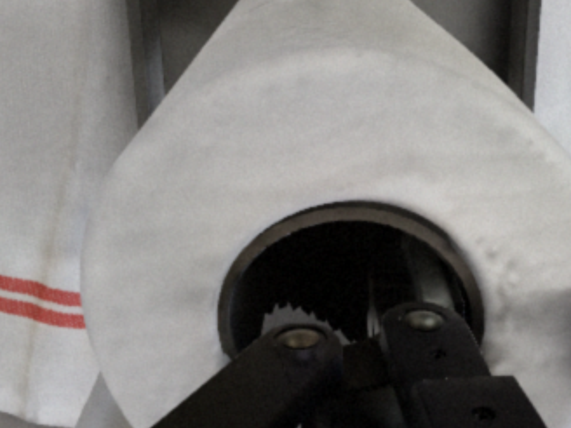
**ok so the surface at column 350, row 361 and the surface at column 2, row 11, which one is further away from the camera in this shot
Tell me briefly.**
the surface at column 2, row 11

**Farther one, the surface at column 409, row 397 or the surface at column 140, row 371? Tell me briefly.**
The more distant is the surface at column 140, row 371.

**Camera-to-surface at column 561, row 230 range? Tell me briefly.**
Its depth is about 5.4 in.

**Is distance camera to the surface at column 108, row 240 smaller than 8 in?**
Yes

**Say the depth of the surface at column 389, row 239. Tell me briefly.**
Somewhere near 8.8 in.

